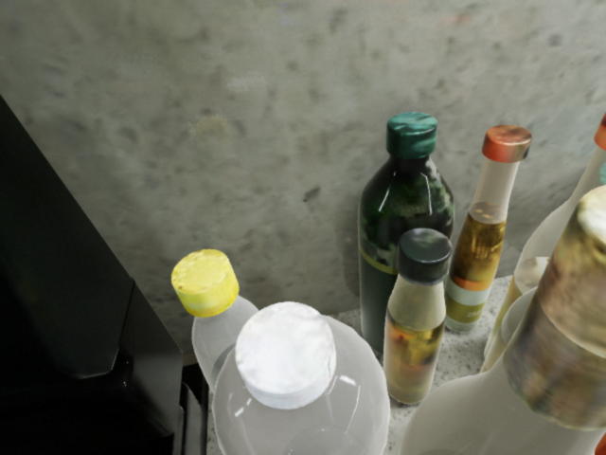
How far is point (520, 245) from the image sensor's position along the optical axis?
37.4cm

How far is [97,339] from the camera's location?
0.633ft

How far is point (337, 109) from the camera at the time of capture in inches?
9.67

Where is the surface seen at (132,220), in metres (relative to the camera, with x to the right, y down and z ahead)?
(-0.131, -0.005, 0.276)

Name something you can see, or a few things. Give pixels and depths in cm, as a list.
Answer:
- small bottle (422,309): 23.2 cm

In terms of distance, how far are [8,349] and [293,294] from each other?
24.0 centimetres

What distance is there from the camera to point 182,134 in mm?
239

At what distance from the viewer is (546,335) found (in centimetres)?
8.7

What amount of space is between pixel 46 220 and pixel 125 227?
0.353ft

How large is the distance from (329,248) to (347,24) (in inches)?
7.21

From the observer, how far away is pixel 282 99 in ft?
0.77

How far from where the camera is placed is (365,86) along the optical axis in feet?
0.78

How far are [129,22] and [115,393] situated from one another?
210 millimetres

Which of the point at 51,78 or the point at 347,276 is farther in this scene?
the point at 347,276

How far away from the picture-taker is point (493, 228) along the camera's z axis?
0.27 metres

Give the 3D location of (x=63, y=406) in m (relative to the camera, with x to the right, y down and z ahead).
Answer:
(-0.140, 0.105, 0.212)

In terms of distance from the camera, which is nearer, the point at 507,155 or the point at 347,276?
the point at 507,155

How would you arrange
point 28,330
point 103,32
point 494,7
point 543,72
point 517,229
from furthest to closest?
point 517,229 → point 543,72 → point 494,7 → point 103,32 → point 28,330
